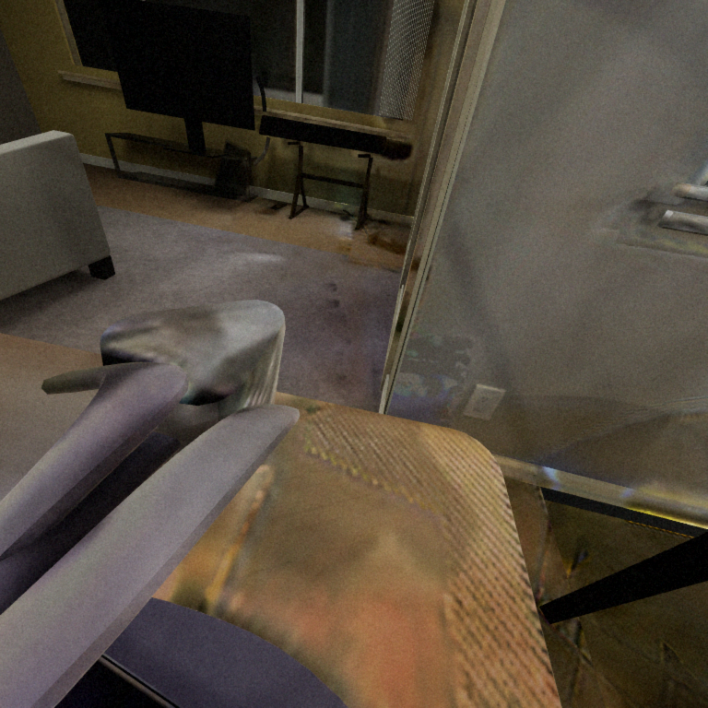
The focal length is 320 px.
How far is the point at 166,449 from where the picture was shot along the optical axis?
8.8 centimetres

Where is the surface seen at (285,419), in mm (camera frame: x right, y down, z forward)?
(-22, 21, 101)

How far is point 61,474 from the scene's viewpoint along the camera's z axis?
6.8 cm

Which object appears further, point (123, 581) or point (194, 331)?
point (194, 331)

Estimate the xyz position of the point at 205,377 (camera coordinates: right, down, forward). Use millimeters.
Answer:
(-49, 8, 103)

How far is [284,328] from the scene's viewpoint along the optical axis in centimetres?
14.1

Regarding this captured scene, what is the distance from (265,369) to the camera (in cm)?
12.5

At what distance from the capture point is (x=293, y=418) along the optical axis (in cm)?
10.6

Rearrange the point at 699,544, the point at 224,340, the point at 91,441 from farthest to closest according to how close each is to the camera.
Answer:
the point at 699,544, the point at 224,340, the point at 91,441

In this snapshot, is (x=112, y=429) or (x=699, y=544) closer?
(x=112, y=429)

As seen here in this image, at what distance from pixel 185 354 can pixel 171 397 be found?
30mm

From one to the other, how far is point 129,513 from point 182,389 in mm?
37

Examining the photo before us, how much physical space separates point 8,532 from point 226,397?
5.0cm

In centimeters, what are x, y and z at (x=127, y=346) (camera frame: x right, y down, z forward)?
(-7.9, -0.3, 11.1)

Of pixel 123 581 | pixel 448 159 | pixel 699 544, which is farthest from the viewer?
pixel 448 159

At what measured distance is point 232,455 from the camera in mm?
76

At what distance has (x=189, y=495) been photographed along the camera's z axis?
0.212 feet

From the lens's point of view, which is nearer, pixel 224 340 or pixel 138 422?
pixel 138 422

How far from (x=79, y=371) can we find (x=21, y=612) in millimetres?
65

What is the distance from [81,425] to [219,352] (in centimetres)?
4.5

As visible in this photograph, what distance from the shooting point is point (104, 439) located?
2.89 inches

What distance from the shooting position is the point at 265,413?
0.100m

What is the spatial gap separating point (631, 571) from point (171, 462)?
847 mm
